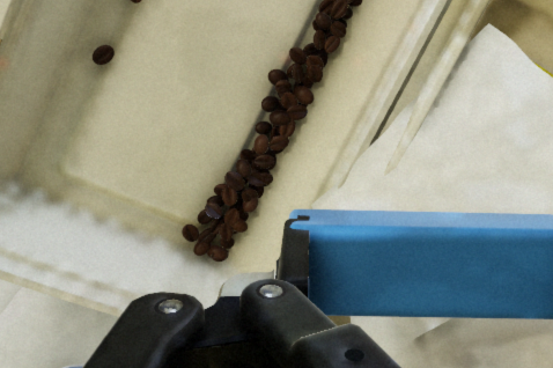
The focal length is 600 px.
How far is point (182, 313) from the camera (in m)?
0.109
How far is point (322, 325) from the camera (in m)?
0.105
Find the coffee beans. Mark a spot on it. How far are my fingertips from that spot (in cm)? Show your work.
Where the fingertips would meet: at (425, 245), depth ≈ 17.0 cm
Coffee beans: at (279, 116), depth ≈ 30.1 cm
Forward = object depth - fingertip depth = 30.1 - 17.0 = 13.1 cm
Right of the fingertips ≈ -5.1 cm
Down from the fingertips ≈ -5.3 cm
Total distance = √(forward² + right² + down²) = √(13.1² + (-5.1)² + (-5.3)²) = 15.0 cm
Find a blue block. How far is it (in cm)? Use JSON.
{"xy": [418, 248], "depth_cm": 15.1}
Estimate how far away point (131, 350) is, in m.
0.098
